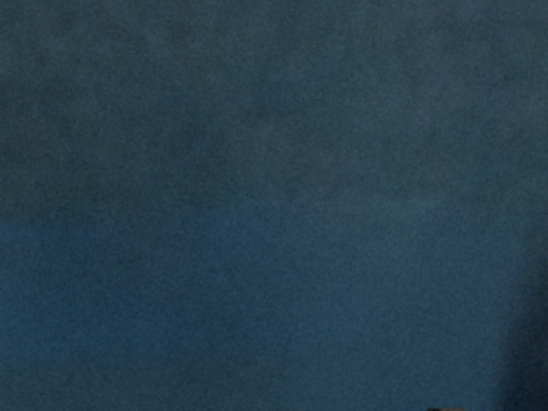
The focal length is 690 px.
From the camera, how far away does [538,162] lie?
35.2 cm

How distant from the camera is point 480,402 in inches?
14.33

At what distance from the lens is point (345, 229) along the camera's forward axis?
1.141ft

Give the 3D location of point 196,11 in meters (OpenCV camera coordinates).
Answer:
(-0.037, -0.091, 0.331)

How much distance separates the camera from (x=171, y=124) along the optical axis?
0.335 meters

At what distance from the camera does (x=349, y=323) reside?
35.4cm

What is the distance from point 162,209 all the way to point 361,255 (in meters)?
0.103

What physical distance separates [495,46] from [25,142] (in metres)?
0.231

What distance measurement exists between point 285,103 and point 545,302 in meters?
0.168

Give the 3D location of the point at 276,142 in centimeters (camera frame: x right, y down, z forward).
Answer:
(0.1, -3.1, 34.0)

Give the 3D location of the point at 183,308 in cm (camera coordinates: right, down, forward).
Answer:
(-4.6, 5.3, 34.6)

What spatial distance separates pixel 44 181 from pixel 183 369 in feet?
0.387

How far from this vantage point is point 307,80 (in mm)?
338

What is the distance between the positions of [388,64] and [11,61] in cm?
18.0

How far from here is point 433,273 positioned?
1.161 ft

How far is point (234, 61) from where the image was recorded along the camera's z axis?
335 millimetres

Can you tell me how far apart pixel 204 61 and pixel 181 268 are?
0.102 metres

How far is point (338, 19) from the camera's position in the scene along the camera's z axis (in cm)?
33.6

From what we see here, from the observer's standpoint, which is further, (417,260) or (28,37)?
(417,260)
